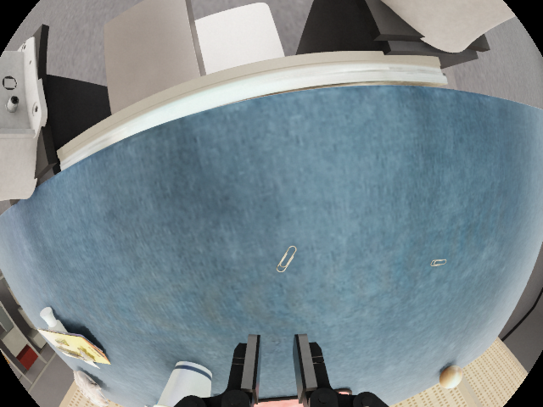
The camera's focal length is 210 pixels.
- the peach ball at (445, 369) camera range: 27.8 cm
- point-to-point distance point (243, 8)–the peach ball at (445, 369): 125.3 cm
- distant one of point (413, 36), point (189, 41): Point (189, 41)
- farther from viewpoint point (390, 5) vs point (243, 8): Point (243, 8)
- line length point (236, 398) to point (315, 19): 40.5 cm
